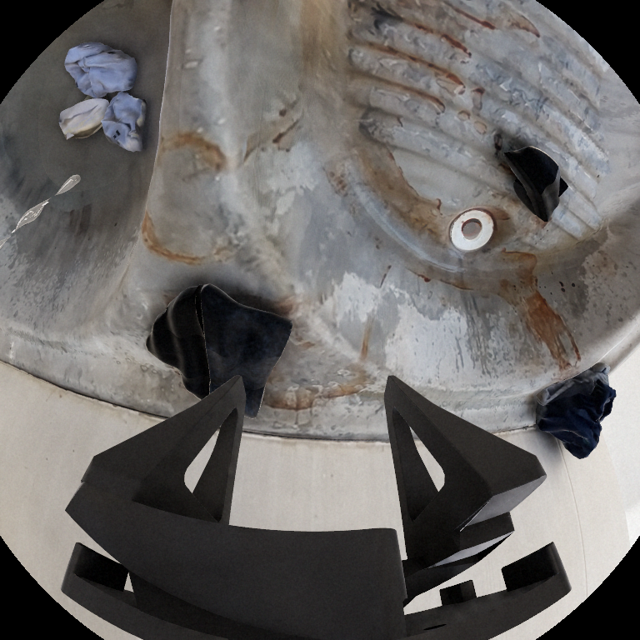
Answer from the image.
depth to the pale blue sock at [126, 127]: 20.2 centimetres
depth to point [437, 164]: 20.8 centimetres
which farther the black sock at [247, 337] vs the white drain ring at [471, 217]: The white drain ring
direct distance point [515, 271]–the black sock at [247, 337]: 37.3 centimetres
